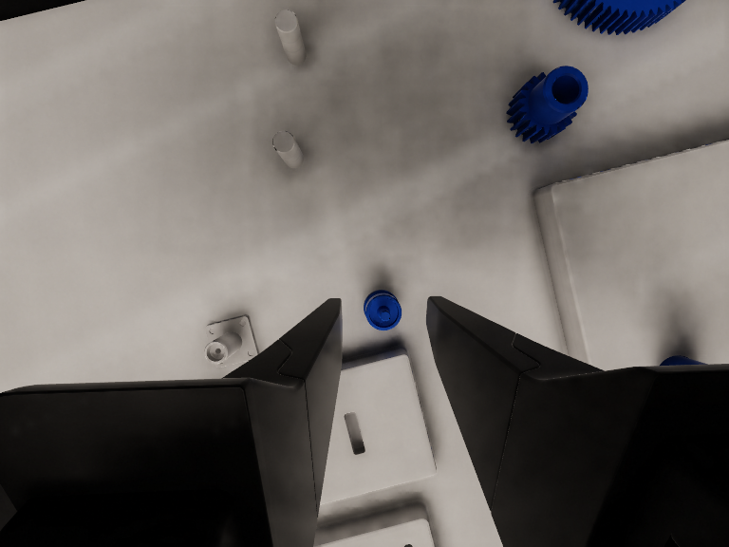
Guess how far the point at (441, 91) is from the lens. 13 cm, roughly.
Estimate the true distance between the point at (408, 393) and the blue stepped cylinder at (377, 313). I get 3 cm.
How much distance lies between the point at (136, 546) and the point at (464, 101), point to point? approx 15 cm
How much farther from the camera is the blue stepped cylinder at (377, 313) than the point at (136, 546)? By about 9 cm.
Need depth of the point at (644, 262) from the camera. Its depth is about 12 cm.
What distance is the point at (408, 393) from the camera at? About 13 cm from the camera.
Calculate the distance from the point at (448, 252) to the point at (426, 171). About 3 cm.
